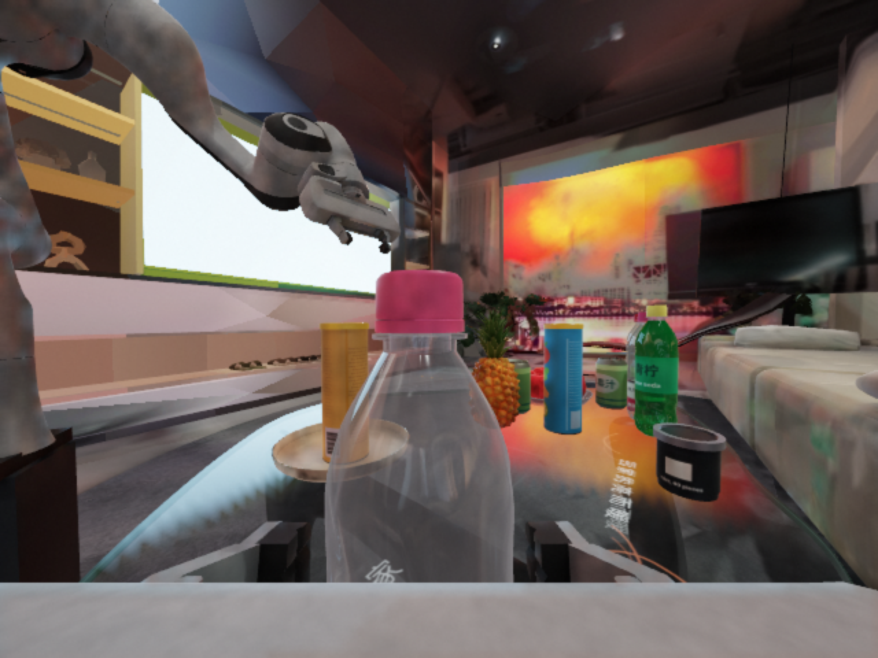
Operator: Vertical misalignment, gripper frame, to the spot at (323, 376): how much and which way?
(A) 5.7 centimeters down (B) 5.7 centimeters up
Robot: (B)
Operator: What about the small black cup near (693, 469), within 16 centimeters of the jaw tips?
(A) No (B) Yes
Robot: (A)
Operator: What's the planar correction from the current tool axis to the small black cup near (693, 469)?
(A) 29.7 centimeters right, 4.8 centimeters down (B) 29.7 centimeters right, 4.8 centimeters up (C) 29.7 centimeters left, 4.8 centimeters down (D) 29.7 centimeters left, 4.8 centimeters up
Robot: (A)
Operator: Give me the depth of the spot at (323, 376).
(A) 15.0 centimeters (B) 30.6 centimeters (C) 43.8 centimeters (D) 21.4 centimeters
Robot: (C)
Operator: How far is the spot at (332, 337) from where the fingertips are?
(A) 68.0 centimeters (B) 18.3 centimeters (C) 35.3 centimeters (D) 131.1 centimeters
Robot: (C)
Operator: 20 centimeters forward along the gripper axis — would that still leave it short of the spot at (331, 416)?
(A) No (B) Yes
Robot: (B)
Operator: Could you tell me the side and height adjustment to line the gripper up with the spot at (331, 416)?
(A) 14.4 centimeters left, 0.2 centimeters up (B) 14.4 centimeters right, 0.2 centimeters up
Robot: (A)
